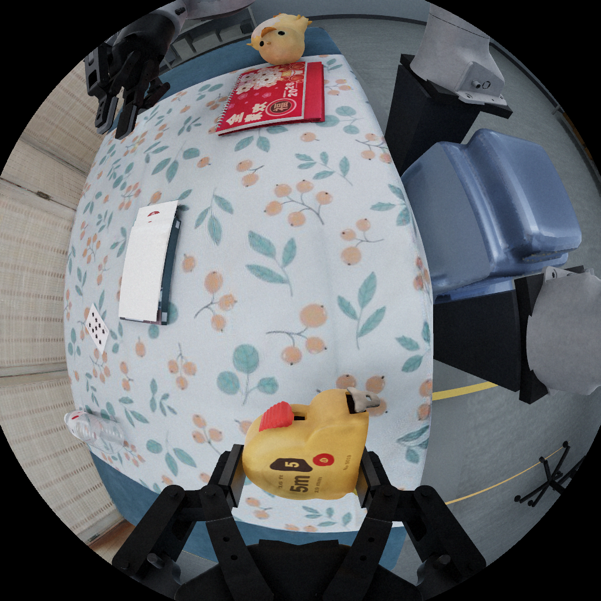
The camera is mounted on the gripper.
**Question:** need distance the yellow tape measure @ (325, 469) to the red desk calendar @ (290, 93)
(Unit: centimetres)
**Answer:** Around 45 centimetres

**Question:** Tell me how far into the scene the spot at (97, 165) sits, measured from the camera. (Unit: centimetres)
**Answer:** Around 35 centimetres

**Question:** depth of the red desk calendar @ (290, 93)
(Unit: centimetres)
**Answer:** Around 25 centimetres

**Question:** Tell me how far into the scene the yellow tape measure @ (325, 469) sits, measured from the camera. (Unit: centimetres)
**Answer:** Around 9 centimetres

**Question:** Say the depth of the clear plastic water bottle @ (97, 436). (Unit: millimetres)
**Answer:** Around 208 millimetres

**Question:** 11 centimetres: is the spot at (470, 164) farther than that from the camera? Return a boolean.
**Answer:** True

